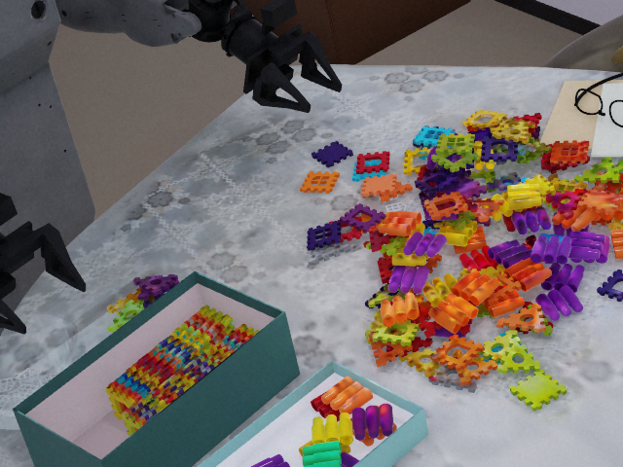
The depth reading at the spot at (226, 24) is 2.17 m.
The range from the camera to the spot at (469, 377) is 1.78 m.
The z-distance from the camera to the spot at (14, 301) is 2.31 m.
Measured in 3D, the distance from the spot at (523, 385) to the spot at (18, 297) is 0.86 m.
